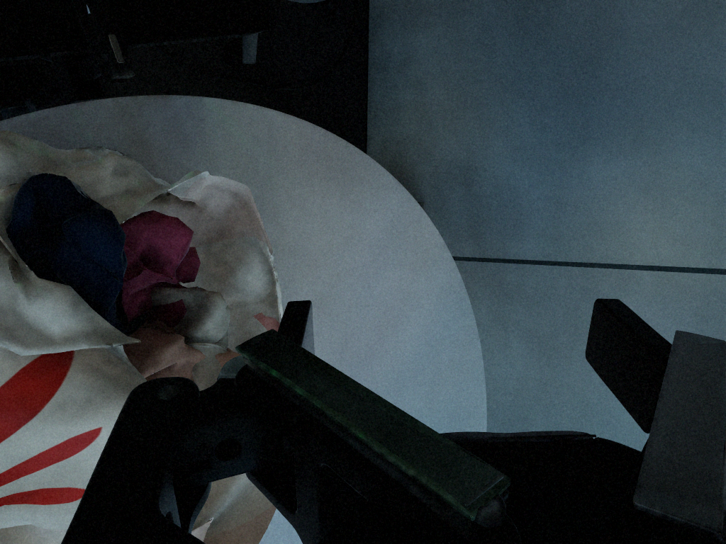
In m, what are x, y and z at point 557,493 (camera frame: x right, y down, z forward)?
(0.032, 0.036, 0.084)

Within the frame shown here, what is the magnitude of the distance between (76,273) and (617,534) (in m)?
0.28

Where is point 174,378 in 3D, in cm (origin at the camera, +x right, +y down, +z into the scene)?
(-4.0, 2.3, 11.0)

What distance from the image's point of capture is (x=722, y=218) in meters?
1.02

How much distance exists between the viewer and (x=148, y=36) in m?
0.45

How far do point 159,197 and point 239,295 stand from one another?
0.386 feet

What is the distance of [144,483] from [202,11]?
1.641ft

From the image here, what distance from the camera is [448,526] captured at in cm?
7.1

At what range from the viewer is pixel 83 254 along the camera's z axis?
0.921 ft

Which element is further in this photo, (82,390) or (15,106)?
(15,106)

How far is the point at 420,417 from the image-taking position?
0.82 m

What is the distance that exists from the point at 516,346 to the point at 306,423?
4.394 ft

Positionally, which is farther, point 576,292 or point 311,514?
point 576,292

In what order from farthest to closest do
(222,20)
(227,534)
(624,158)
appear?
1. (624,158)
2. (222,20)
3. (227,534)

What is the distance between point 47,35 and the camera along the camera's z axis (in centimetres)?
39.8

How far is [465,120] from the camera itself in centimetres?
143.6

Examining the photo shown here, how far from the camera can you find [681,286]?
1078 mm

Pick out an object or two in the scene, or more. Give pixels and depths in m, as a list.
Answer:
- maroon cloth (169,240): 0.346 m
- off-white cloth (213,316): 0.388 m
